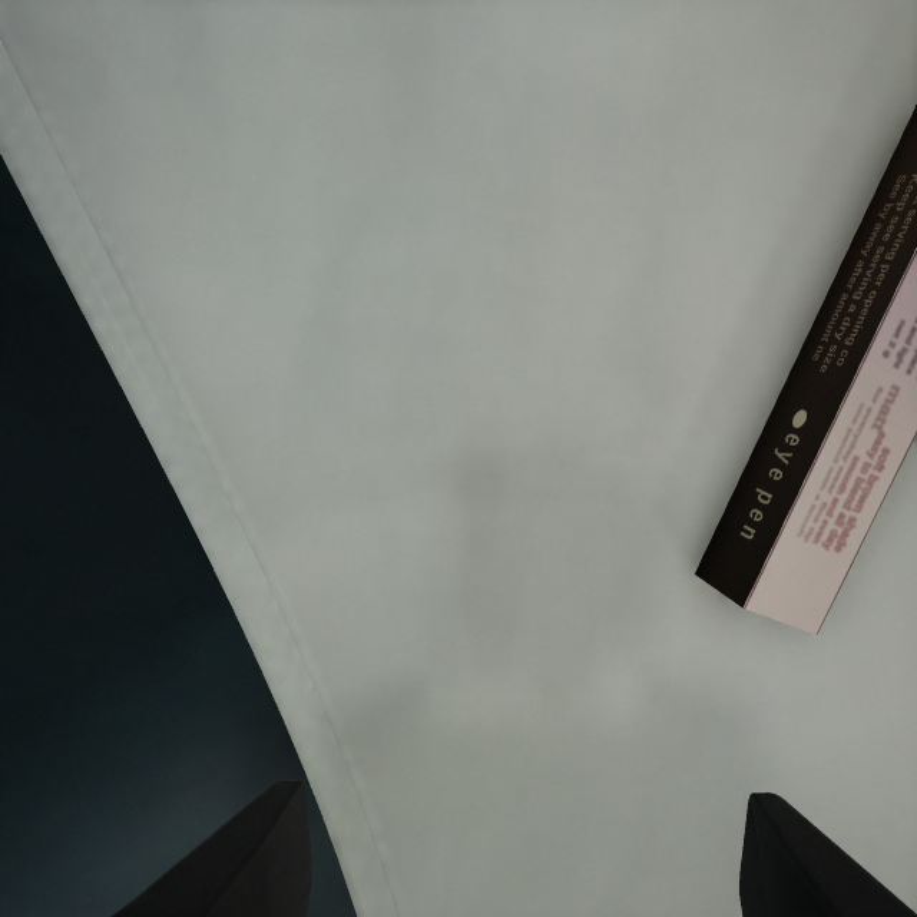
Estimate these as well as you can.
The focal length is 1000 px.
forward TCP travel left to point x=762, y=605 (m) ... 0.10
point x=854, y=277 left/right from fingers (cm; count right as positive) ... 7
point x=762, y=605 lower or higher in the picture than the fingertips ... higher
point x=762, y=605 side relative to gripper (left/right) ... right
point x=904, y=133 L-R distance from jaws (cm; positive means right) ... 8
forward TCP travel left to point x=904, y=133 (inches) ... 5
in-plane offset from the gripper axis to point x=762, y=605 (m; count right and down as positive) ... 0.05, 0.03
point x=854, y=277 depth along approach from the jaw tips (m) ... 0.13
